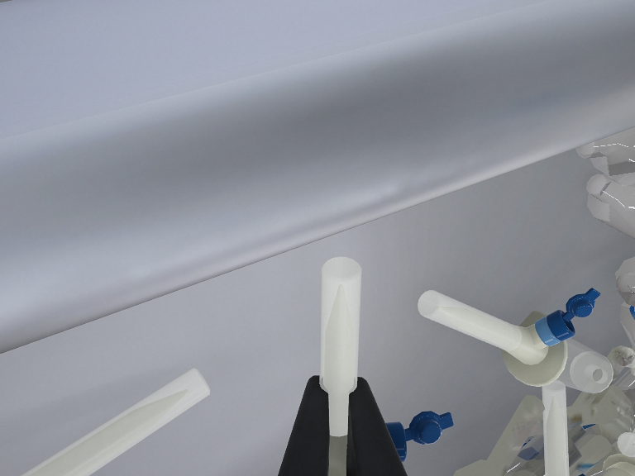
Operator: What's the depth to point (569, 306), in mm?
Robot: 149 mm
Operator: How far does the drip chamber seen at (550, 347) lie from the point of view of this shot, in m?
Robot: 0.158 m
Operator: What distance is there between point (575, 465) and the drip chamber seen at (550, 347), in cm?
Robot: 7.2 cm
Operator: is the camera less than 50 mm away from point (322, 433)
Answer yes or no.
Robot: no
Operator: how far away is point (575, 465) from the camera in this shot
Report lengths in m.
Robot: 0.203 m
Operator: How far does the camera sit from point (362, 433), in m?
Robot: 0.092 m
